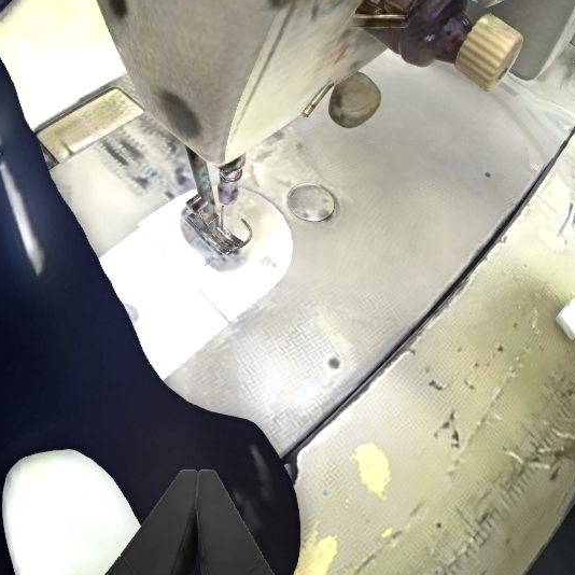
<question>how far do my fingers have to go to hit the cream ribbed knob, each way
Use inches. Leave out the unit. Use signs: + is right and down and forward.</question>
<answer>(+2.6, -4.1, +0.5)</answer>
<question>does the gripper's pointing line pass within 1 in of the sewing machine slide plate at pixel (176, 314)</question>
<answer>Yes.</answer>
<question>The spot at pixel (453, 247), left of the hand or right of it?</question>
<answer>right</answer>
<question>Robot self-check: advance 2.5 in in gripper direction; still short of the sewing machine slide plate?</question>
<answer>Yes.</answer>
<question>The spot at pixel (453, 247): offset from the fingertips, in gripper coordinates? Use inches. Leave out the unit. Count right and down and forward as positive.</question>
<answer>(+4.8, -1.2, +4.7)</answer>
